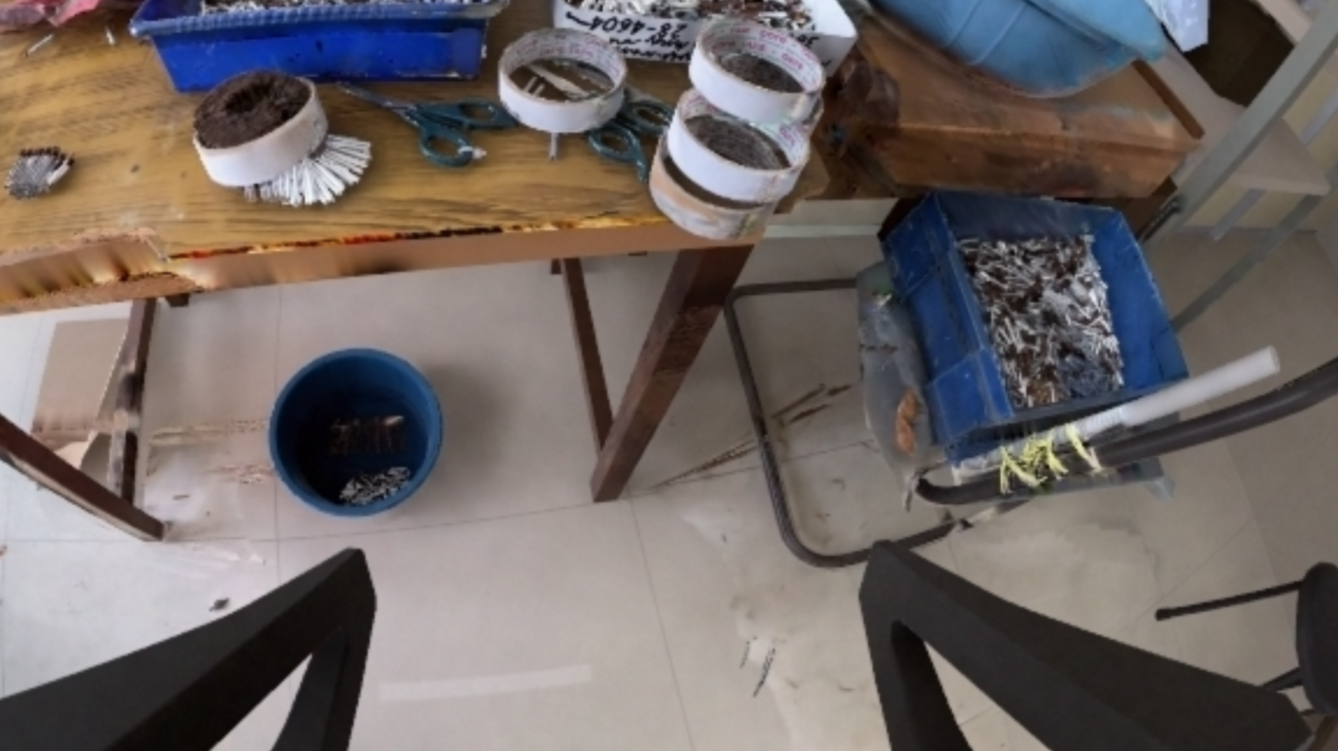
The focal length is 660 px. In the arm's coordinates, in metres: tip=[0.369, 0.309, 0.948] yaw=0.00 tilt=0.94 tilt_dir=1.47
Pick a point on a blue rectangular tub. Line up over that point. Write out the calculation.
Blue rectangular tub: at (205, 36)
Spot straight below the gripper: (518, 676)
Gap right in the image ≈ -0.257 m
Gap up in the image ≈ 0.322 m
Image right, in the arm's axes = (cos(yaw), sin(yaw)) = (cos(0.00), sin(0.00)) = (1.000, 0.000)
Image up, in the arm's axes = (-sin(yaw), cos(yaw)) = (0.000, 1.000)
Move = gap right × image right + gap up × image up = -0.257 × (1.000, 0.000) + 0.322 × (0.000, 1.000) = (-0.257, 0.322) m
New position = tip + move = (0.369, 0.309) + (-0.257, 0.322) = (0.112, 0.631) m
Length of the move = √((-0.257)² + 0.322²) = 0.412 m
Already lined up (within 0.02 m)? 0.412 ≥ 0.02, so no
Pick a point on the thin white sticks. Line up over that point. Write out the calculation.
Thin white sticks: at (326, 161)
Spot straight below the gripper: (518, 676)
Gap right in the image ≈ -0.149 m
Gap up in the image ≈ 0.249 m
Image right, in the arm's axes = (cos(yaw), sin(yaw)) = (cos(0.00), sin(0.00)) = (1.000, 0.000)
Image up, in the arm's axes = (-sin(yaw), cos(yaw)) = (0.000, 1.000)
Move = gap right × image right + gap up × image up = -0.149 × (1.000, 0.000) + 0.249 × (0.000, 1.000) = (-0.149, 0.249) m
New position = tip + move = (0.369, 0.309) + (-0.149, 0.249) = (0.220, 0.558) m
Length of the move = √((-0.149)² + 0.249²) = 0.290 m
Already lined up (within 0.02 m)? 0.290 ≥ 0.02, so no
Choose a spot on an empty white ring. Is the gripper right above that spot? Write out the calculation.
Empty white ring: at (566, 119)
Spot straight below the gripper: (518, 676)
Gap right in the image ≈ -0.008 m (as if seen from straight overhead; perspective puts the point's pixel right of the landing spot)
Gap up in the image ≈ 0.296 m
Image right, in the arm's axes = (cos(yaw), sin(yaw)) = (cos(0.00), sin(0.00)) = (1.000, 0.000)
Image up, in the arm's axes = (-sin(yaw), cos(yaw)) = (0.000, 1.000)
Move = gap right × image right + gap up × image up = -0.008 × (1.000, 0.000) + 0.296 × (0.000, 1.000) = (-0.008, 0.296) m
New position = tip + move = (0.369, 0.309) + (-0.008, 0.296) = (0.361, 0.605) m
Length of the move = √((-0.008)² + 0.296²) = 0.296 m
Lined up (within 0.02 m)? 0.296 ≥ 0.02, so no
